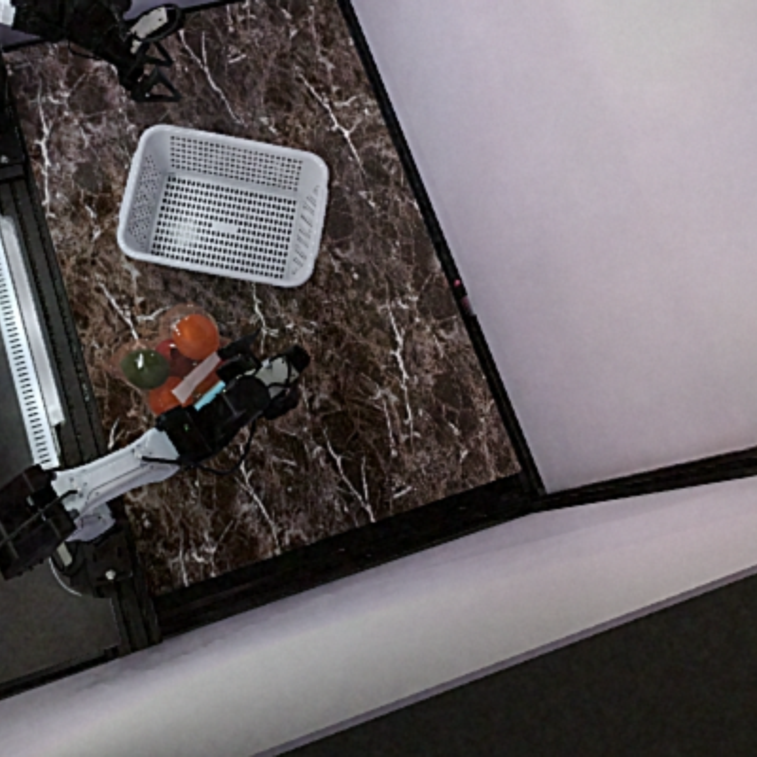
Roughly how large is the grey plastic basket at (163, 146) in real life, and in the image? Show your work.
Real size ≈ 35.7 cm
Edge pixels: (127, 186), (323, 225)
Size in the image = sqrt((323 - 127)^2 + (225 - 186)^2) = 200 px
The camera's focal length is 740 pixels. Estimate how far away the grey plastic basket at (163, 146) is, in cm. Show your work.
Distance = focal length * real size / size in the image = 740 * 35.7 / 200 = 132.1 cm
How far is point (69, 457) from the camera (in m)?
1.305
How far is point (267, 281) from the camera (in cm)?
130.2
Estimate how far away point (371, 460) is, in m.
1.347
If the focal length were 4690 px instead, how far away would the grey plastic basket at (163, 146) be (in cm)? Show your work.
Distance = focal length * real size / size in the image = 4690 * 35.7 / 200 = 837.2 cm
